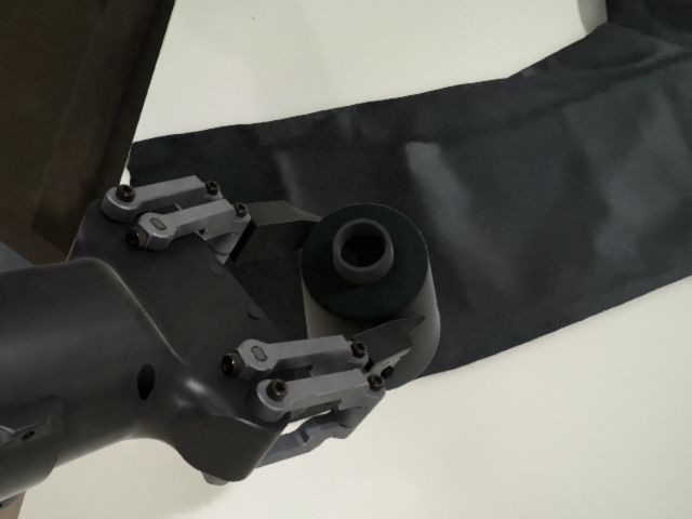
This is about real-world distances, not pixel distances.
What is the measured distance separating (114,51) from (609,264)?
726 mm

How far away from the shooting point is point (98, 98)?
0.882 metres

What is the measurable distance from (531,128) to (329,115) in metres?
0.165

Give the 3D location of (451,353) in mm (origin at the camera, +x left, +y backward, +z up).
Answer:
(-75, -467, -66)

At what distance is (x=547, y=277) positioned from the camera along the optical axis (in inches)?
18.95

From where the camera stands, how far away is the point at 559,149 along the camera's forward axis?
51.9 cm

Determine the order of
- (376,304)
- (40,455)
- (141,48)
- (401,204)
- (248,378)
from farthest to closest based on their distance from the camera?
(141,48), (401,204), (376,304), (248,378), (40,455)

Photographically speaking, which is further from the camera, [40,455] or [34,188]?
[34,188]

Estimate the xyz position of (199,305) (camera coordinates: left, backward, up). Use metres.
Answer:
(0.042, -0.190, -0.013)

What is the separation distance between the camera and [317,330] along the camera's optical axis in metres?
0.285

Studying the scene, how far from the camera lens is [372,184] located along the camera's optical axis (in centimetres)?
51.9

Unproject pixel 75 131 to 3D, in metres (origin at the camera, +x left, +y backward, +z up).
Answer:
(0.344, -0.835, 0.163)

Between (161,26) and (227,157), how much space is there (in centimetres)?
54.2

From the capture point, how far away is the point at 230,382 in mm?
174

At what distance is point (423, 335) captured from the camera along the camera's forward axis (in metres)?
0.293

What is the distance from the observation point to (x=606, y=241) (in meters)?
0.488

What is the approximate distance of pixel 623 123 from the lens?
52.3 cm

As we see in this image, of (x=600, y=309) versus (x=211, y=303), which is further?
(x=600, y=309)

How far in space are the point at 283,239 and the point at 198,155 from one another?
0.302m

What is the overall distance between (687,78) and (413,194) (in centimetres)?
24.5

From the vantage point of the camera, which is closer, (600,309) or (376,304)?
(376,304)

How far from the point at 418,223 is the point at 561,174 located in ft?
0.389

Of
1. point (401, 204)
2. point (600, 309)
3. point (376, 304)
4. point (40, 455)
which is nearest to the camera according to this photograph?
point (40, 455)
